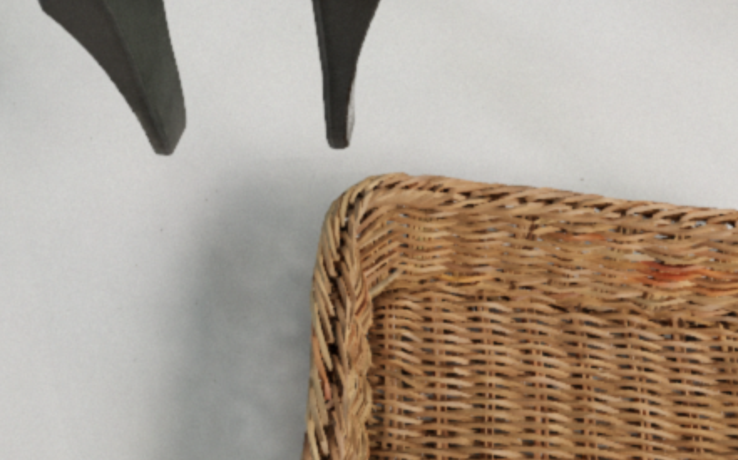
What's the camera depth reading for the point at 163,114? Measure in centimeters.
27
How far off is the point at 522,124 from whoever took this picture? Measure in centimeters.
49
Given 80cm, is the point at 429,420 nearer the camera than that? Return a boolean.
True
Camera distance of the point at 154,32? Measure in centimeters.
26
Any idea how far the point at 77,49 is from the point at 435,144? Measure in centimeters.
22
How far apart are the point at 625,184 and the point at 163,114 in real space, point to point? Measure in centimeters.
30
Where along the depth axis is the point at 435,144, counting from the camera? Measure in centimeters.
47
How far does the point at 625,184 lie from the point of view of this shot? Measure in centimeters.
48
